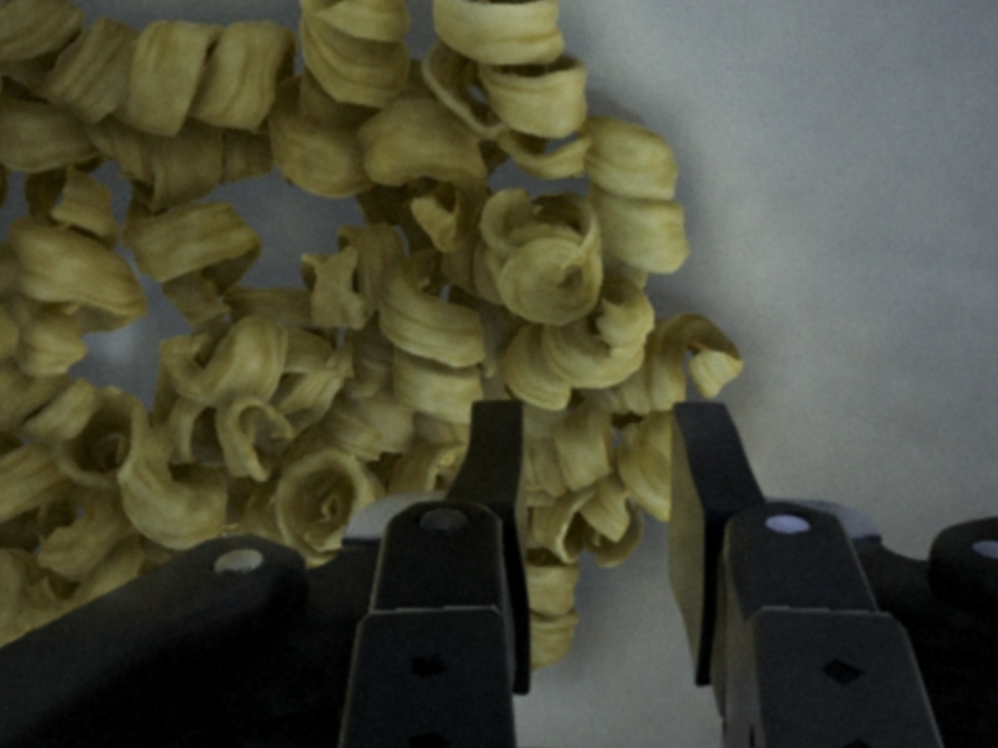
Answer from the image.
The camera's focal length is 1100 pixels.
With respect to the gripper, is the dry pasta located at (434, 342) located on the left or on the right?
left
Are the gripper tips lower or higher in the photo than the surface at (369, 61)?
lower
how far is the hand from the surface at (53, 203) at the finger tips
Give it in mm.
~104mm
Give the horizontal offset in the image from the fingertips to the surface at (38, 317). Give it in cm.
left: 9.1cm
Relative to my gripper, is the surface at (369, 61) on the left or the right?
left
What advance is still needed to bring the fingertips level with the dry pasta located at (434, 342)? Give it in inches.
~1.3in
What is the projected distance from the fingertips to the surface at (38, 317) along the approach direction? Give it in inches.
~1.2in
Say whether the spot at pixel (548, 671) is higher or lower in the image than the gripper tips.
lower
